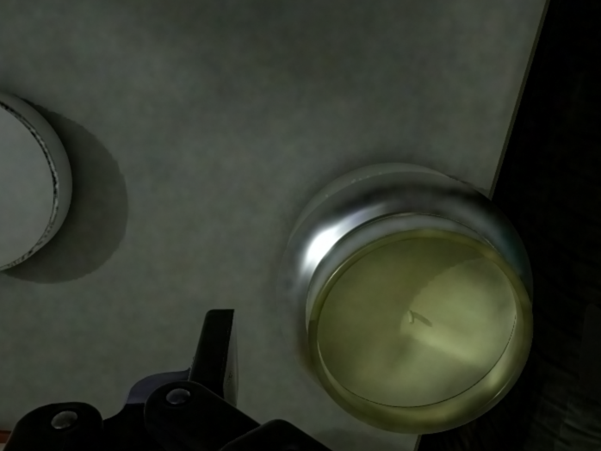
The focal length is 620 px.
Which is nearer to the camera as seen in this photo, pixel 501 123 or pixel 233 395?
pixel 233 395

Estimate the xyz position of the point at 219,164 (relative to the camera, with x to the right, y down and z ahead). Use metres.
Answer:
(-0.028, -0.021, 0.219)

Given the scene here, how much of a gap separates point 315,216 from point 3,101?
0.353 feet

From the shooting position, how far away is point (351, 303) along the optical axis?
0.184 metres

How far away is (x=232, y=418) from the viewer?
103 mm

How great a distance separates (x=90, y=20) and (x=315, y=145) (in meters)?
0.086

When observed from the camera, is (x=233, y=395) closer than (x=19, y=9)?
Yes

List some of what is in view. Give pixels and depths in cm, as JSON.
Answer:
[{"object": "round container", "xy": [361, 305], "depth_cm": 18.4}]

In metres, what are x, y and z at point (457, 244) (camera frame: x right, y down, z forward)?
(0.045, 0.006, 0.178)

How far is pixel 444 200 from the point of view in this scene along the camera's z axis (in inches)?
6.99

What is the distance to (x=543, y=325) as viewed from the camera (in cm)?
32.4

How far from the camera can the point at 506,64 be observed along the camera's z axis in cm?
21.0

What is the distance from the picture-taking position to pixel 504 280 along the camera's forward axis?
0.181 m

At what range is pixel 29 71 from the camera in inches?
8.25

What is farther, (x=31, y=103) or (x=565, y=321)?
(x=565, y=321)

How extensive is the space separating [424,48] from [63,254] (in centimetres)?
14.7

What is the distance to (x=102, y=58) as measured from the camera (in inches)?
8.21

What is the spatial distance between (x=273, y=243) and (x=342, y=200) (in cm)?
5.2
